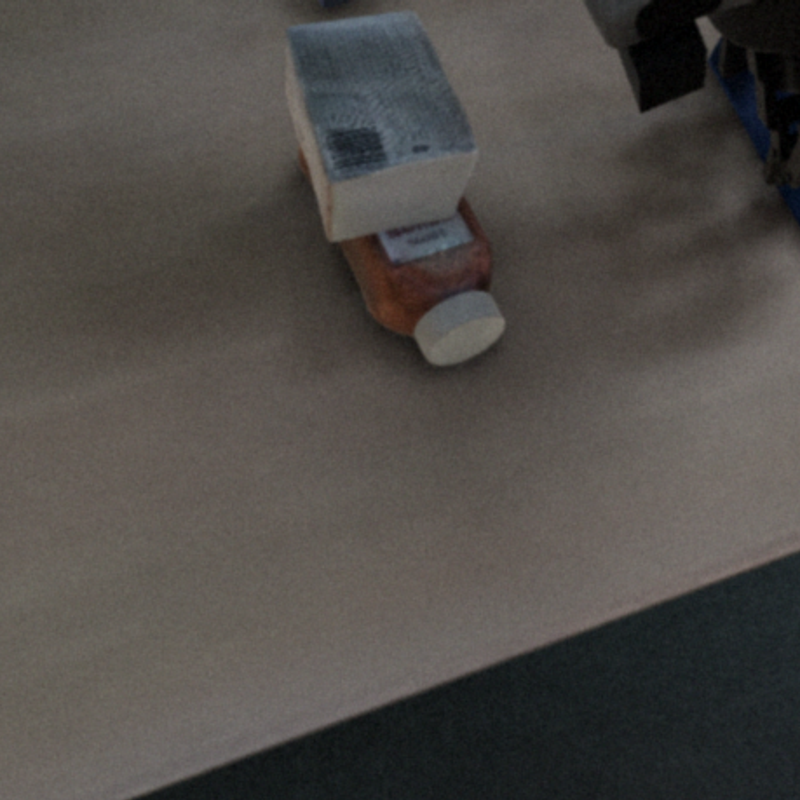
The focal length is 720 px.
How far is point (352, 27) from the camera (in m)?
0.34
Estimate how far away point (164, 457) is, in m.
0.35
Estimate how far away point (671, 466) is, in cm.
34.8
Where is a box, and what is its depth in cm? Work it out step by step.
Position in the image: (356, 94)
Endpoints: (350, 17), (411, 224)
Span in pixels = sqrt((411 - 350)**2 + (224 - 17)**2) = 216 px
Real span ~ 10.5 cm
Distance = focal length * real span / span in pixels = 720 * 10.5 / 216 = 35.0 cm
